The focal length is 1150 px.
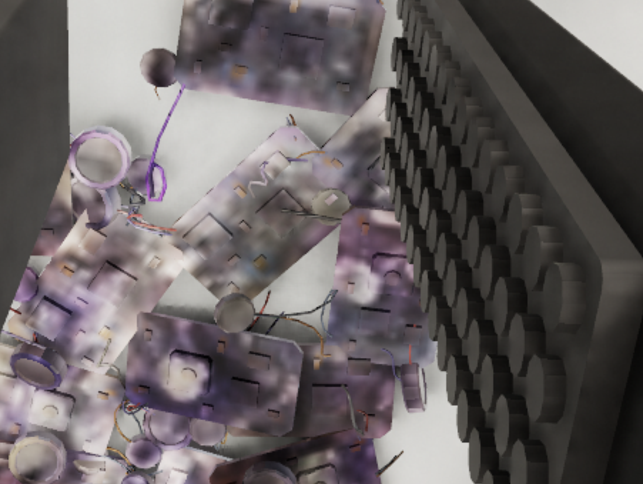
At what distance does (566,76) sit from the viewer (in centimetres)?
7.1

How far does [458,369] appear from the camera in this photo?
7.2cm

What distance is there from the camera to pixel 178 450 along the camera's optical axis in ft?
0.55

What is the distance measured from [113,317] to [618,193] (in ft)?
0.37

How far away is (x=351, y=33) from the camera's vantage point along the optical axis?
0.14 meters

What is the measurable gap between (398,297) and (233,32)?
0.139 ft

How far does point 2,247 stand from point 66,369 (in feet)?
0.28

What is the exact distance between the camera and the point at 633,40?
14.9 cm

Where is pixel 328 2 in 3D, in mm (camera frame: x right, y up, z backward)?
(1, 29, -142)

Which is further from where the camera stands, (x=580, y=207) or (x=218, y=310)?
(x=218, y=310)

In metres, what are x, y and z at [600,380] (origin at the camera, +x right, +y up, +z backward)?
(0.012, -0.006, -0.051)

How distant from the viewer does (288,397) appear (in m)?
0.16

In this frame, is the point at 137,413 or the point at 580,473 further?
the point at 137,413

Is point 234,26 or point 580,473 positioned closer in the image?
point 580,473

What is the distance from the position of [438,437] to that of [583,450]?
122mm

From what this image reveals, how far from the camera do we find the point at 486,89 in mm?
72

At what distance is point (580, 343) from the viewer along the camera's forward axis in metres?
0.05
